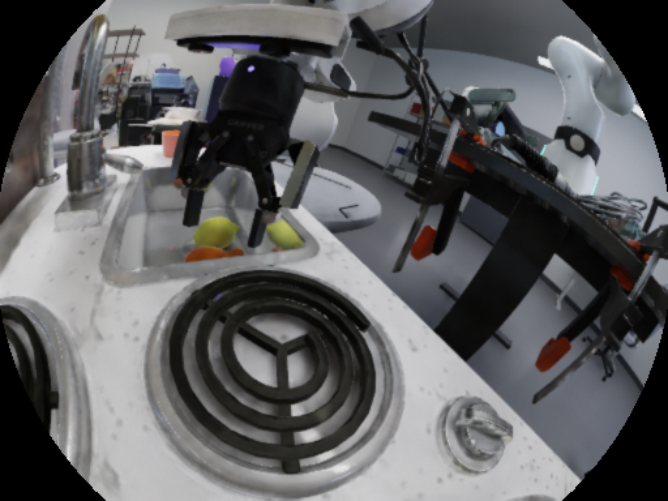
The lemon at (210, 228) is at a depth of 23.9 centimeters.
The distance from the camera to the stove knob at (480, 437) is 7.7 centimeters.
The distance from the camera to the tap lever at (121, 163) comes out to 16.7 centimeters.
